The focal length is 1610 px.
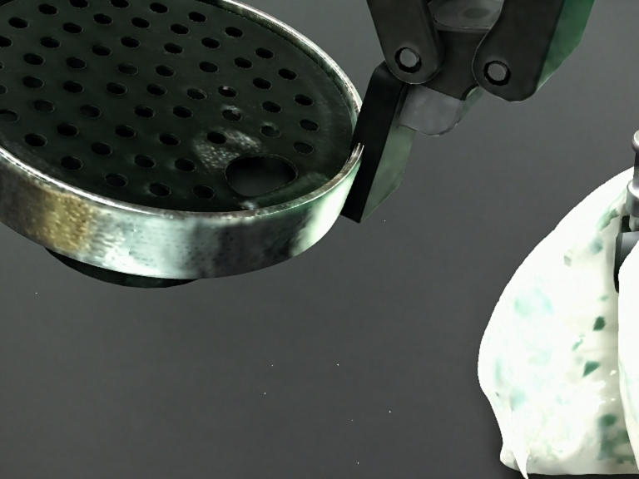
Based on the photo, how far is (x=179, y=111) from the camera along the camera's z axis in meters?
0.356

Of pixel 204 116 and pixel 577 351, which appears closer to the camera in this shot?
pixel 204 116

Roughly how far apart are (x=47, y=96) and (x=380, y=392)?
1.387ft

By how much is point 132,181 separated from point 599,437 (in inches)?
15.86

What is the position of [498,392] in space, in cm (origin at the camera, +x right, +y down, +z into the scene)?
(7.6, 6.5, 68.5)

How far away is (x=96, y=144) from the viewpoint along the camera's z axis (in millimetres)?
317

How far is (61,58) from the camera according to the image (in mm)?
337

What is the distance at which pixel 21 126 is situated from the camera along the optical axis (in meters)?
0.315

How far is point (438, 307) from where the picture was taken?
787 mm

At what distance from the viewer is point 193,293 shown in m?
0.750

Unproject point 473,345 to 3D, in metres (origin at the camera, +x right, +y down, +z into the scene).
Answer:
(0.074, 0.051, 0.770)

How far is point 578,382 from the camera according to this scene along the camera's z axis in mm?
658

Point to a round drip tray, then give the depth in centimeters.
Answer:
(189, 254), 30.7 centimeters

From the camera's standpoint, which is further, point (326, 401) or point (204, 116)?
point (326, 401)

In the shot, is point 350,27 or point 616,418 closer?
point 616,418

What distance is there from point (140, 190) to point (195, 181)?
0.040 feet

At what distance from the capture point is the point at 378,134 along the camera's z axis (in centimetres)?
33.1

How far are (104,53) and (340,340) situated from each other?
396mm
